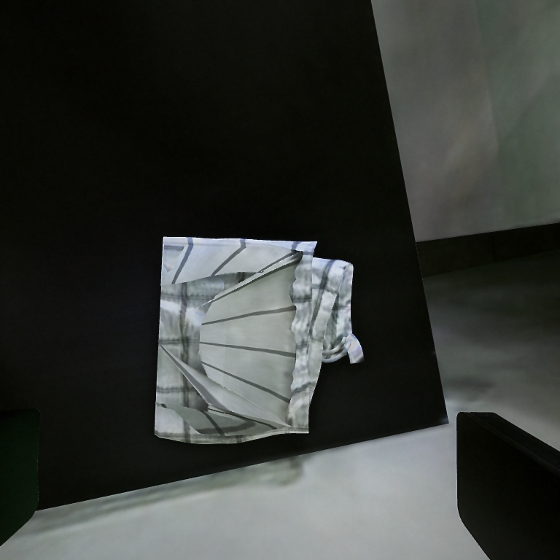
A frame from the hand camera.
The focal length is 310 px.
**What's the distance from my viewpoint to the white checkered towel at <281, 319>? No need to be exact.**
22cm.

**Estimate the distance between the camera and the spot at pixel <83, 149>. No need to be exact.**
22cm.

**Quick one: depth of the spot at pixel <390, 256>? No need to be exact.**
23cm.

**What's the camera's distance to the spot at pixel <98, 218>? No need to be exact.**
22cm.

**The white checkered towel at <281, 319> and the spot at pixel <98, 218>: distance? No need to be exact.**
15cm.

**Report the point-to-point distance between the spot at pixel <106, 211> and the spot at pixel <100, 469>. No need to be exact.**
20cm.

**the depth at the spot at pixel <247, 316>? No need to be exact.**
22cm.

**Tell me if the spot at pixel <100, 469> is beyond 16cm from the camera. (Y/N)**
Y.

